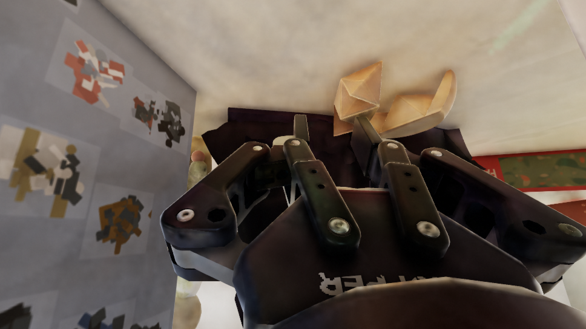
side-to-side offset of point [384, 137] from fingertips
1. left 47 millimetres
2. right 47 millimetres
2. right 47 millimetres
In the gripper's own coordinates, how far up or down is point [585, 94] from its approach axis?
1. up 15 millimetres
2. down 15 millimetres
1. up 15 millimetres
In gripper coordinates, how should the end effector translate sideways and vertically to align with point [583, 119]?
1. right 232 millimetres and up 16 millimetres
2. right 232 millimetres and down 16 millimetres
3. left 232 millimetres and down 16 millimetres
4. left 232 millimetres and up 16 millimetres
2. right 232 millimetres and down 16 millimetres
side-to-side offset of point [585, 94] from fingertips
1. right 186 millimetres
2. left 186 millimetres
1. right 186 millimetres
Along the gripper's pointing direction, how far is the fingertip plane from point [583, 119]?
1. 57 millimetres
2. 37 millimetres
1. 57 millimetres
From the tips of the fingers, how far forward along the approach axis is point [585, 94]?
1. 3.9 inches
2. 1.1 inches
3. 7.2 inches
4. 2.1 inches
2. 1.1 inches
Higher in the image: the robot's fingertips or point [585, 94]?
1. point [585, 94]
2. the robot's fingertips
1. point [585, 94]
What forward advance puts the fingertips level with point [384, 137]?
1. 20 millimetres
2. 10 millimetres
1. 20 millimetres
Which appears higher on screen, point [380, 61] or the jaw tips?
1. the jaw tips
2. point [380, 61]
2. point [380, 61]
